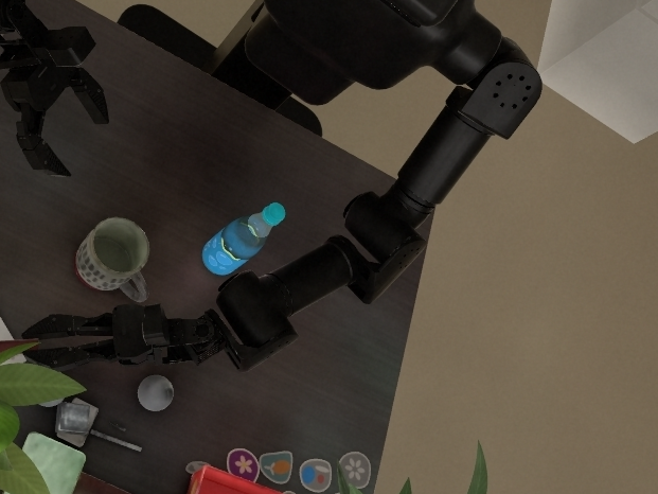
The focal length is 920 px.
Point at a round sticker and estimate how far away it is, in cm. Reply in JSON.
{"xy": [318, 481], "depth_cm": 157.1}
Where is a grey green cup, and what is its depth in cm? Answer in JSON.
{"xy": [121, 251], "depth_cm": 154.2}
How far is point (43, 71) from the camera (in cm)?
127.2
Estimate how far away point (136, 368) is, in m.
1.496
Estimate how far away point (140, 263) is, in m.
1.477
